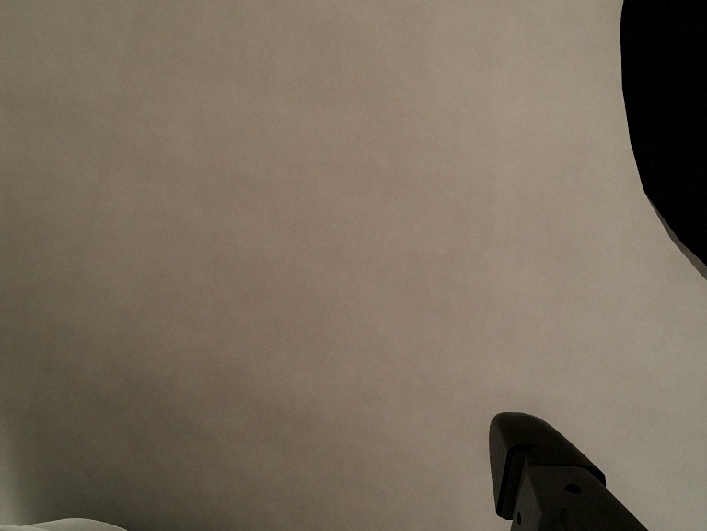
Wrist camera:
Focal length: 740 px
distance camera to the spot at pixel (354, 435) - 170 mm
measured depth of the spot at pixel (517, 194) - 128 mm
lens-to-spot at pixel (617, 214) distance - 120 mm
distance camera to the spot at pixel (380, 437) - 166 mm
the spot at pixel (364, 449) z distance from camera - 170 mm
